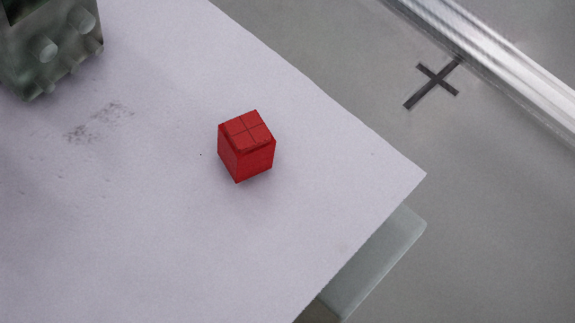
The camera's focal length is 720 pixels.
> I need to know: is the red toy brick seen at (250, 130) nearer the camera than the spot at (270, 69) is?
Yes.
> What's the distance to the spot at (32, 39) from the camera position?
About 506 mm.
> How far is the spot at (295, 281) from where the picture was taken?
About 503 mm.
> the depth at the spot at (164, 214)?
About 519 mm.
> Estimate how far from the lens the spot at (220, 101) is.
About 572 mm.
> How far is the spot at (316, 161) from where the picture was taken?
About 553 mm.
> So is the spot at (78, 135) further from the camera than 1000 mm, would you say?
No.
